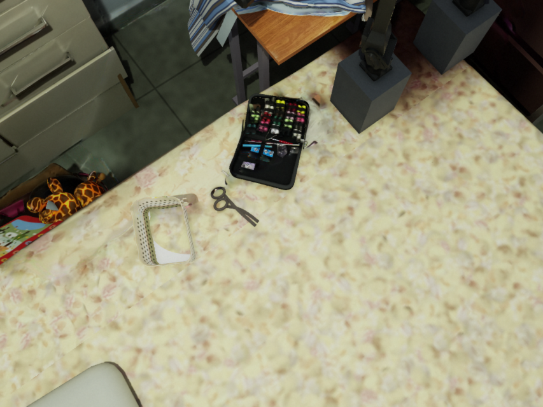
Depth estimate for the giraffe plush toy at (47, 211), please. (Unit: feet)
Around 5.2ft.
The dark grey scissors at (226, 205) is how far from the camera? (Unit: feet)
Looks like 4.5ft.
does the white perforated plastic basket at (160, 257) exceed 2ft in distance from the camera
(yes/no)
yes
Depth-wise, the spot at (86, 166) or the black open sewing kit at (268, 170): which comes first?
The black open sewing kit at (268, 170), it seems.
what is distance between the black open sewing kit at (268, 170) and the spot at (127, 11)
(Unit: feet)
About 4.3ft apart.
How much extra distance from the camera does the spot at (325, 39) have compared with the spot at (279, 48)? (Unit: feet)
3.0ft more distance.
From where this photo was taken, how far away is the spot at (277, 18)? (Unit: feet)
The depth is 4.4ft.
